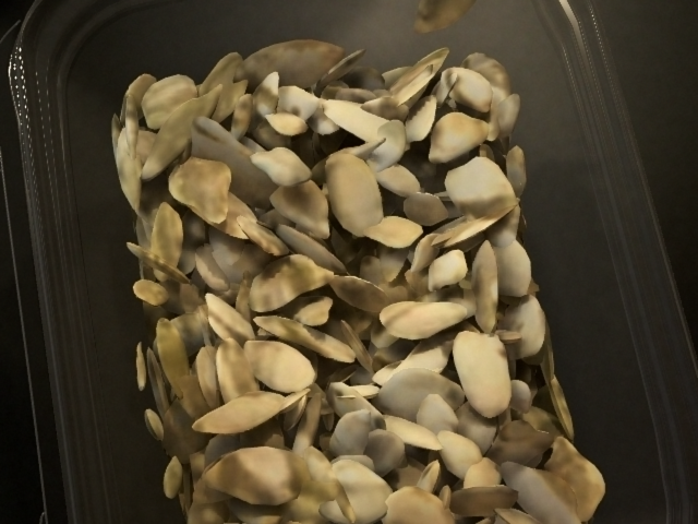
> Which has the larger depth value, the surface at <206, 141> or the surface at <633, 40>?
surface at <633, 40>
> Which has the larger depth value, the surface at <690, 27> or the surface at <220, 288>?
surface at <690, 27>
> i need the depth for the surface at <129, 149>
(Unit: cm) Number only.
36.1
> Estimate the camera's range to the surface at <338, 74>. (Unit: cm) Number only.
37.3
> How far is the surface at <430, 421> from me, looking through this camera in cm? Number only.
34.5
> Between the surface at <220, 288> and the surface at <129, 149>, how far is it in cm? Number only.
4.2
